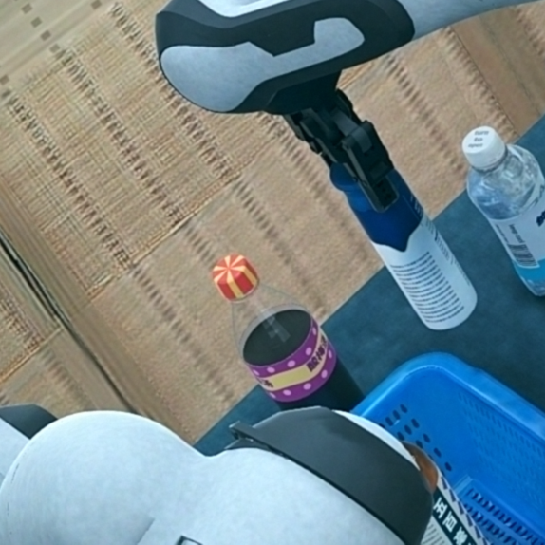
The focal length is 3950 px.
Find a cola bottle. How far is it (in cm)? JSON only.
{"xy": [289, 342], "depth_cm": 303.4}
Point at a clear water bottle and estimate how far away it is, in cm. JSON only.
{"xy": [532, 252], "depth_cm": 315.3}
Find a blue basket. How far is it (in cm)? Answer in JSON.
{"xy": [537, 479], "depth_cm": 299.5}
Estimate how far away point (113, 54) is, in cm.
375.9
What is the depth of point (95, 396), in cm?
392.6
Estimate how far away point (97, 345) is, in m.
3.902
